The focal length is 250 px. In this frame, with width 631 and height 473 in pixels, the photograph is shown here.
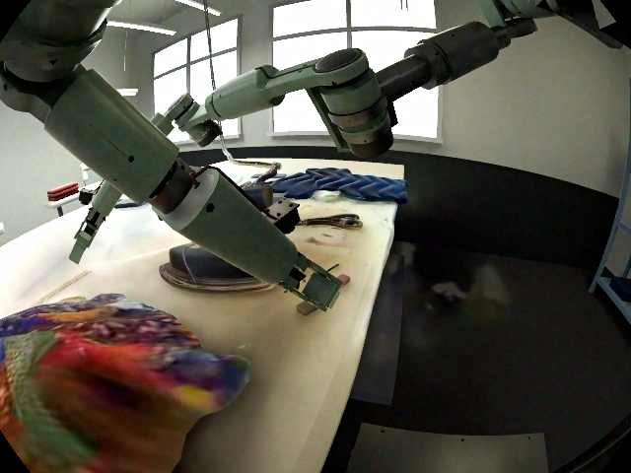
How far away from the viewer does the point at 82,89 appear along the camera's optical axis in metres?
0.075

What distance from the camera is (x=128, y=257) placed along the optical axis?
0.425 m

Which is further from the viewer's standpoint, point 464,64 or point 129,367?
point 464,64

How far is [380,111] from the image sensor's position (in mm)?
266

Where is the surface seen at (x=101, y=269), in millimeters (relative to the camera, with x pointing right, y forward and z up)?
(-425, 377, -65)

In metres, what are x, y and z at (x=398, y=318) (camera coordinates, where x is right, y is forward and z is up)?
(0.143, 0.407, -0.141)

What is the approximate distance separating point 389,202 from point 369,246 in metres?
0.324

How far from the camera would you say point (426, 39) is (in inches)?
9.74

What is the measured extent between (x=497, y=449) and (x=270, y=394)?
69.3 cm

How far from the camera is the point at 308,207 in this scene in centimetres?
69.8

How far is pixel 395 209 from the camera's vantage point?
2.244 ft

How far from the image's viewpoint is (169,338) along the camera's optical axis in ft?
0.668

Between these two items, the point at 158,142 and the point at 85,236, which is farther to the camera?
the point at 85,236

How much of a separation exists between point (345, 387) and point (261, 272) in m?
0.134

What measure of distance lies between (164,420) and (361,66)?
35.9 centimetres

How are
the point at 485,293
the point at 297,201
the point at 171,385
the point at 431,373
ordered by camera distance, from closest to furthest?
the point at 171,385, the point at 297,201, the point at 431,373, the point at 485,293

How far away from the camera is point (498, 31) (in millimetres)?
236
